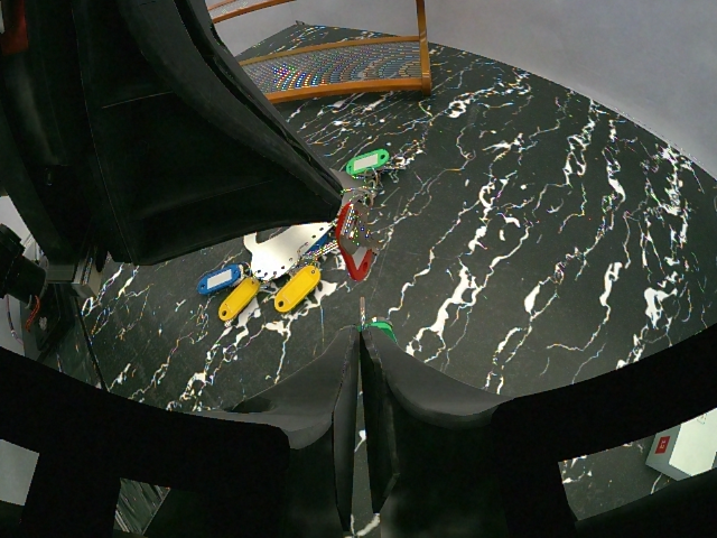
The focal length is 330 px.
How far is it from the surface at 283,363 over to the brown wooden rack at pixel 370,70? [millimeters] About 403 millimeters, straight-line.
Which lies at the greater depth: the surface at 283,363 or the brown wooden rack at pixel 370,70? Looks like the brown wooden rack at pixel 370,70.
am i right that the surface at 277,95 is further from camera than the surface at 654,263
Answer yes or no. yes
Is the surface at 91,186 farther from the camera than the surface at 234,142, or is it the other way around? The surface at 234,142 is the farther one.
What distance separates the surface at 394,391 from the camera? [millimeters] The surface at 394,391 sits about 49 millimeters away.
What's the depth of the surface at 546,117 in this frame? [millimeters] Close to 340 millimeters.
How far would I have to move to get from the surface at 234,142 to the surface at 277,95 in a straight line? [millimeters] They're about 389 millimeters apart.
